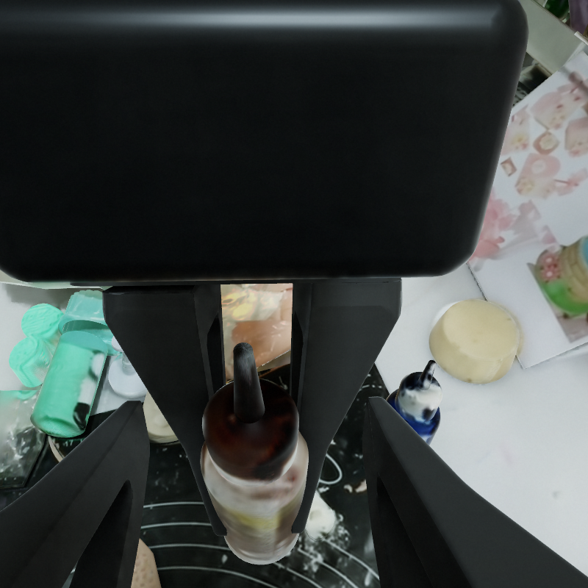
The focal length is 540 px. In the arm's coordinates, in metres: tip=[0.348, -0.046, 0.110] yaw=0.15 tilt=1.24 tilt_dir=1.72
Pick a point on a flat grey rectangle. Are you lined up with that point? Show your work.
Flat grey rectangle: pixel (19, 443)
Where the gripper would land, going straight down: (262, 535)
Gap right in the picture ≈ -0.168 m
Gap up in the picture ≈ 0.103 m
Picture right, in the arm's axes = (cos(yaw), sin(yaw)) = (cos(0.15), sin(0.15)) = (0.989, 0.149)
Picture up, in the arm's axes = (-sin(yaw), cos(yaw)) = (-0.149, 0.989)
Move = gap right · picture right + gap up · picture up = -0.168 · (0.989, 0.149) + 0.103 · (-0.149, 0.989) = (-0.181, 0.077) m
Goal = tip + move = (0.348, -0.046) + (-0.181, 0.077) = (0.167, 0.031) m
Distance to move = √((-0.181)² + 0.077²) = 0.197 m
Lined up (within 0.02 m)? 0.197 ≥ 0.02, so no
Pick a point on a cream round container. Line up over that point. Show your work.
Cream round container: pixel (486, 351)
Where the gripper would land, going straight down: (262, 535)
Gap right in the picture ≈ 0.159 m
Gap up in the picture ≈ 0.159 m
Picture right, in the arm's axes = (cos(yaw), sin(yaw)) = (cos(0.15), sin(0.15)) = (0.989, 0.149)
Picture up, in the arm's axes = (-sin(yaw), cos(yaw)) = (-0.149, 0.989)
Move = gap right · picture right + gap up · picture up = 0.159 · (0.989, 0.149) + 0.159 · (-0.149, 0.989) = (0.134, 0.181) m
Goal = tip + move = (0.348, -0.046) + (0.134, 0.181) = (0.482, 0.135) m
Distance to move = √(0.134² + 0.181²) = 0.225 m
Lined up already (within 0.02 m)? 0.225 ≥ 0.02, so no
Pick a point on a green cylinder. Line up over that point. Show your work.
Green cylinder: pixel (82, 378)
Where the gripper would land, going straight down: (262, 535)
Gap right in the picture ≈ -0.125 m
Gap up in the picture ≈ 0.138 m
Picture right, in the arm's axes = (cos(yaw), sin(yaw)) = (cos(0.15), sin(0.15)) = (0.989, 0.149)
Picture up, in the arm's axes = (-sin(yaw), cos(yaw)) = (-0.149, 0.989)
Move = gap right · picture right + gap up · picture up = -0.125 · (0.989, 0.149) + 0.138 · (-0.149, 0.989) = (-0.144, 0.118) m
Goal = tip + move = (0.348, -0.046) + (-0.144, 0.118) = (0.204, 0.072) m
Distance to move = √((-0.144)² + 0.118²) = 0.186 m
Lined up already (within 0.02 m)? 0.186 ≥ 0.02, so no
